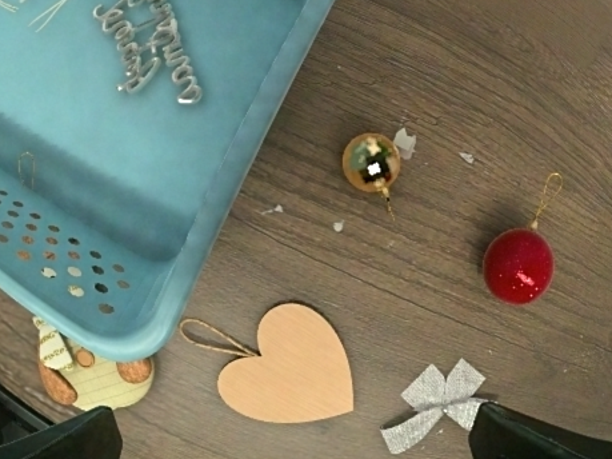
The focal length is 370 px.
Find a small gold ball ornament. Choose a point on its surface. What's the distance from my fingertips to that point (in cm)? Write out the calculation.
Where the fingertips would meet: at (297, 441), depth ~ 7.2 cm
Small gold ball ornament: at (370, 155), depth ~ 17.4 cm
Ahead = object depth - fingertip depth = 17.4 - 7.2 = 10.2 cm
Right of the fingertips ~ 3.7 cm
Down from the fingertips ~ -7.3 cm
Total distance = sqrt(ahead**2 + right**2 + down**2) = sqrt(10.2**2 + 3.7**2 + (-7.3)**2) = 13.1 cm
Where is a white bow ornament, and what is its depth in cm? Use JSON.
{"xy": [464, 407], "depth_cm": 18.5}
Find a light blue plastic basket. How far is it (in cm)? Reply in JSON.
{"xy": [124, 158], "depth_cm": 19.3}
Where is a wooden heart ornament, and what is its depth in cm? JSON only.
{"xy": [292, 363], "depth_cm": 18.6}
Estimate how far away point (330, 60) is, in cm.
20.7
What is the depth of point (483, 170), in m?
0.206
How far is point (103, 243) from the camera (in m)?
0.175
